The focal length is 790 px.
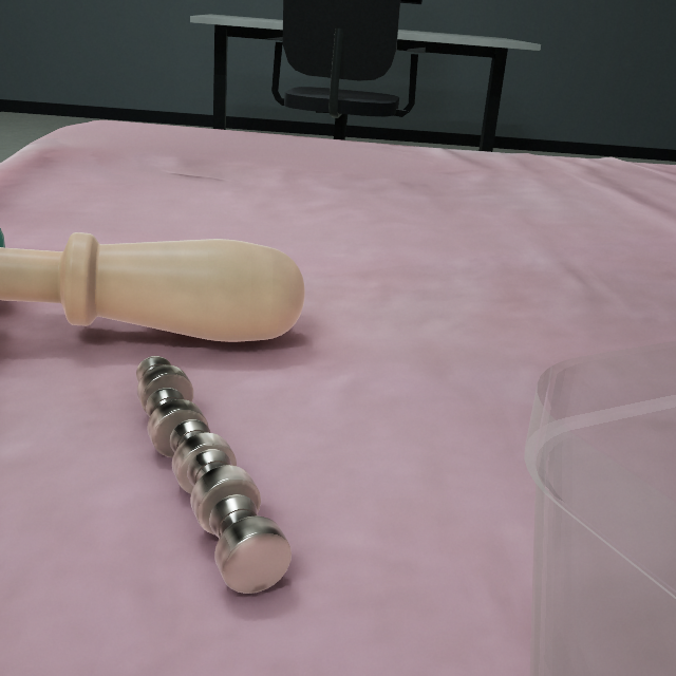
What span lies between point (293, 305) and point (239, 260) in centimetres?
2.1

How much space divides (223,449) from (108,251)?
87mm

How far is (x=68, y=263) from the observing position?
0.713 feet

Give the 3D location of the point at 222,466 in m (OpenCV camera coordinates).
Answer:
(-0.022, 0.025, 0.152)

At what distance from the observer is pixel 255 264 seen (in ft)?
0.748

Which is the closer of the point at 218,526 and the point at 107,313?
the point at 218,526

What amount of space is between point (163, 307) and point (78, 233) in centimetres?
3.2

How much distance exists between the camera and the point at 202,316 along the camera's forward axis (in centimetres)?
22.5

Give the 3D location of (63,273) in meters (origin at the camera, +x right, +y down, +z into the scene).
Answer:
(-0.076, -0.018, 0.218)

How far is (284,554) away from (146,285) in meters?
0.108

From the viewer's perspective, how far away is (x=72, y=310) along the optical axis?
22.0cm

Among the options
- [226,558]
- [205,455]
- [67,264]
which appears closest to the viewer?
[226,558]

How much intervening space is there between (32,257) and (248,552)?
0.414ft

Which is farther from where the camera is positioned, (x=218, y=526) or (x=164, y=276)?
(x=164, y=276)

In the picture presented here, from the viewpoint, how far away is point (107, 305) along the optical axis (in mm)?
224

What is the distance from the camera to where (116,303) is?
22.3 cm

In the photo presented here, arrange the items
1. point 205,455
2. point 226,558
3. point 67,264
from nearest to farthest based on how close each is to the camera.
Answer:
point 226,558 < point 205,455 < point 67,264

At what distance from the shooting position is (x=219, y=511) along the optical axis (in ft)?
0.478

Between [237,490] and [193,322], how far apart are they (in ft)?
0.286

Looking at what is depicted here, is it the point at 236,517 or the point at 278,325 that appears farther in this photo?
the point at 278,325

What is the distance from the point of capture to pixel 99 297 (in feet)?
0.729

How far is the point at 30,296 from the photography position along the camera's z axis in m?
0.223

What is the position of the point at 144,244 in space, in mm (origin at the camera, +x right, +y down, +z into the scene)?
(-56, -27, 229)
